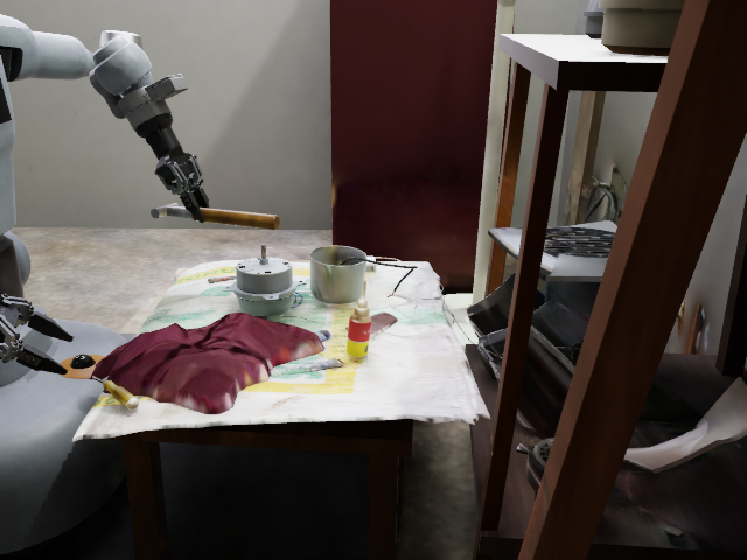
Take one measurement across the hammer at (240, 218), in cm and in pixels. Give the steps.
Actual span ≈ 14.9 cm
Edges: (202, 214), (280, 223)
Span in the image = √((280 - 202)² + (223 - 214)²) = 79 px
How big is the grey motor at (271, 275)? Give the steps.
Actual span ≈ 10.2 cm
Edges: (235, 275), (292, 275)
Span in the image = 292 - 235 = 57 px
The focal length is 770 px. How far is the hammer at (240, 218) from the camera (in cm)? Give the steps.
Distance from the camera = focal length × actual span / span in the image = 770 × 14.9 / 79 = 145.2 cm
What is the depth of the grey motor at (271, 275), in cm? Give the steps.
Distance from the camera = focal length × actual span / span in the image = 770 × 10.2 / 57 = 137.8 cm
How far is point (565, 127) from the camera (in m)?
2.987
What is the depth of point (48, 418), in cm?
122.7
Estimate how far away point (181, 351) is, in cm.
116.3
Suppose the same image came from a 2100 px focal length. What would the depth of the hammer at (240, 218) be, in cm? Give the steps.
Distance from the camera = focal length × actual span / span in the image = 2100 × 14.9 / 79 = 396.1 cm
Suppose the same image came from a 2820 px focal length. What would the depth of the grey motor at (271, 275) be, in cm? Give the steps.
Distance from the camera = focal length × actual span / span in the image = 2820 × 10.2 / 57 = 504.6 cm
